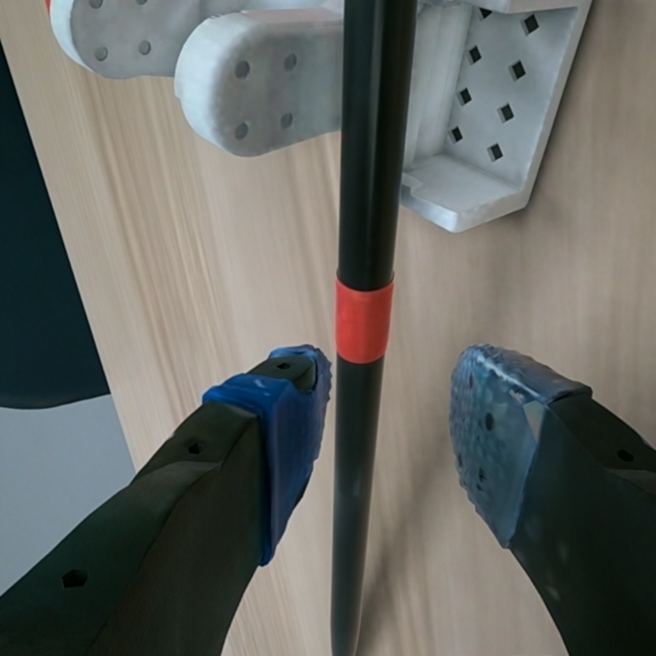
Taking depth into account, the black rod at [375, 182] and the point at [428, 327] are 7 centimetres apart.
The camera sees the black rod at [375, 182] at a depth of 12 centimetres.
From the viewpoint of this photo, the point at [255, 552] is 10 centimetres away.
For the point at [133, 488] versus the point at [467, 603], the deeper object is the point at [467, 603].
